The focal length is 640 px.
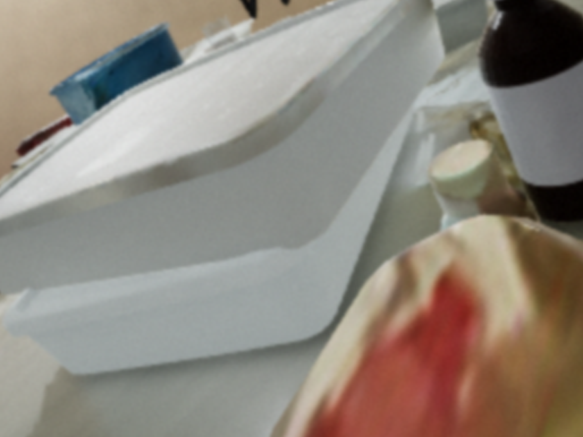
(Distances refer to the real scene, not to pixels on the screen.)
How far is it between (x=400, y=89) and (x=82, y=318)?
249mm

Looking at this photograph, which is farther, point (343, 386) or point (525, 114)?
point (525, 114)

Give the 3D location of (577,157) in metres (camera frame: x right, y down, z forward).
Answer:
(0.144, -0.030, 0.302)

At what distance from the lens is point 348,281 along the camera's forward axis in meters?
0.387

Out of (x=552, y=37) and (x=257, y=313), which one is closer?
(x=552, y=37)

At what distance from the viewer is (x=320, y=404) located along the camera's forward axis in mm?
181

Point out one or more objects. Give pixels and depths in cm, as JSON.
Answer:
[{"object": "brown bottle", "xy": [545, 114], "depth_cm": 29.5}]

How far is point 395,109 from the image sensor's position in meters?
0.390

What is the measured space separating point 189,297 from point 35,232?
0.436ft

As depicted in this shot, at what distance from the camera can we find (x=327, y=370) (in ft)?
0.635

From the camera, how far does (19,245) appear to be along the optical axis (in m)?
0.429

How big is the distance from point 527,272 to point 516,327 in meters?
0.024

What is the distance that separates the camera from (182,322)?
0.377 m

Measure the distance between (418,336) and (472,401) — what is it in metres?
0.036

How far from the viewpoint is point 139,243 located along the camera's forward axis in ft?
1.199

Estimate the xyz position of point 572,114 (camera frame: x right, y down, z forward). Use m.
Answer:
(0.138, -0.051, 0.291)

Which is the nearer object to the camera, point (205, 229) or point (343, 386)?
point (343, 386)

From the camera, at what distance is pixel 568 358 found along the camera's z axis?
0.147 metres
